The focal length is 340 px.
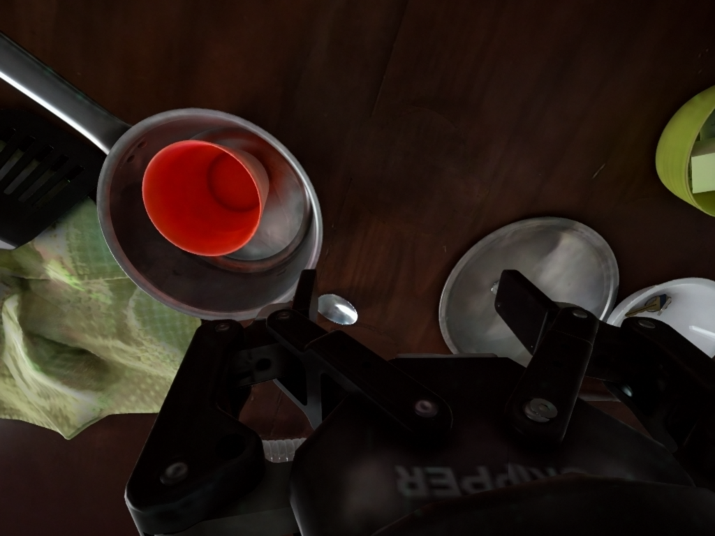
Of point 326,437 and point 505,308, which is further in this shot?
point 505,308

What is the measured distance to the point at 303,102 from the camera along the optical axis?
0.287 m

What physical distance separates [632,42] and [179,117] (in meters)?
0.356

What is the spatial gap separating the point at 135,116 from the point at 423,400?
1.079 feet

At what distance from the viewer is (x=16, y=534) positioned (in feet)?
1.594

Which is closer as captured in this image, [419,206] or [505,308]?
[505,308]

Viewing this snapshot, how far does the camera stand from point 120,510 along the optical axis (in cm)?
47.6

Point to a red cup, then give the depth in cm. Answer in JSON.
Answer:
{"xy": [185, 184], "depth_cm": 26.6}

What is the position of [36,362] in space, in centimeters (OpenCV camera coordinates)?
(-30.3, 8.9, 32.3)

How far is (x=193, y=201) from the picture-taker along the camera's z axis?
27.6 centimetres

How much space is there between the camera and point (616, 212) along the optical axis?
33.8 centimetres

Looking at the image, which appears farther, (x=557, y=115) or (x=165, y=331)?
(x=165, y=331)

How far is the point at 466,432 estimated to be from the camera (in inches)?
2.97

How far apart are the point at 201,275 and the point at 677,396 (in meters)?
0.312

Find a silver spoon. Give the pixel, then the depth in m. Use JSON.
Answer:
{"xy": [330, 301], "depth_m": 0.360}

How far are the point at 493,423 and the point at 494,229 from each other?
0.291 m

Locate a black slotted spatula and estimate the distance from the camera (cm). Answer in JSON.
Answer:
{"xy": [19, 222], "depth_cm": 26.6}

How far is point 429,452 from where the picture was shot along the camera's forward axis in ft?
0.232

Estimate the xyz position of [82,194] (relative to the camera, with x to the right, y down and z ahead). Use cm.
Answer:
(-22.8, -6.1, 28.3)

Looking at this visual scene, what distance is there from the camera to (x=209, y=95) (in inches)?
11.08
